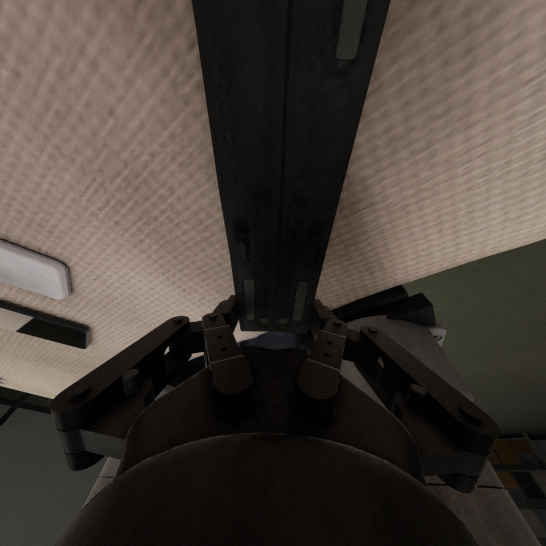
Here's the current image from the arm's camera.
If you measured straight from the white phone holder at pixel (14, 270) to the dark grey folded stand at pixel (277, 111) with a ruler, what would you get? around 32.7 centimeters
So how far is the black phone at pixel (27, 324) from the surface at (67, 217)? around 24.5 centimeters
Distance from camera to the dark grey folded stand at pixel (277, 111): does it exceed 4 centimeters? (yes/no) yes
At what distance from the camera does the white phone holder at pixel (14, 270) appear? around 20.2 centimeters
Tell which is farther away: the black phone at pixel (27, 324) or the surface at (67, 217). the black phone at pixel (27, 324)
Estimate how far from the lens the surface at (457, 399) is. around 6.2 centimeters
